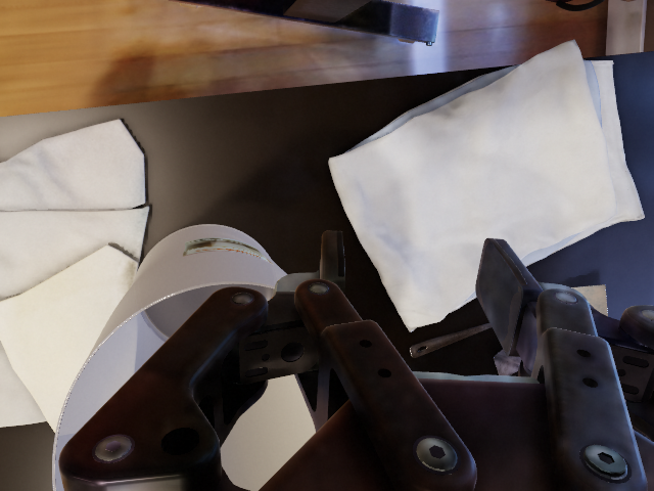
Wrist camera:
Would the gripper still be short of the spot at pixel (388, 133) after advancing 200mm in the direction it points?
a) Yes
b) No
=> a)
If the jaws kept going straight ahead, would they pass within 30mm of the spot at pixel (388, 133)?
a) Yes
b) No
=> b)
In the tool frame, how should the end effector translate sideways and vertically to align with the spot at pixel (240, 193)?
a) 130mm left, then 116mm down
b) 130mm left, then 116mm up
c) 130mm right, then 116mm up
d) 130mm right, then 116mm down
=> a)
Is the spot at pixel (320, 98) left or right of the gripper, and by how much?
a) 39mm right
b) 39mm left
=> b)
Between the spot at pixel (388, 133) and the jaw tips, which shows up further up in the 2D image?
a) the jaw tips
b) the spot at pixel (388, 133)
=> b)
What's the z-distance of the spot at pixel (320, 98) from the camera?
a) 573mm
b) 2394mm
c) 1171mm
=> a)
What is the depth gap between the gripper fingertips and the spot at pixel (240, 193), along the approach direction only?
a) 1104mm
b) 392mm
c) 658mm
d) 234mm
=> b)
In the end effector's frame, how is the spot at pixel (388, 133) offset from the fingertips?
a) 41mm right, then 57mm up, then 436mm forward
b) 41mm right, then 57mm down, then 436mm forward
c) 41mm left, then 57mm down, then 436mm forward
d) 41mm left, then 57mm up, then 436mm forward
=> b)
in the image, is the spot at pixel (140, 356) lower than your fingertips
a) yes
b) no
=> a)
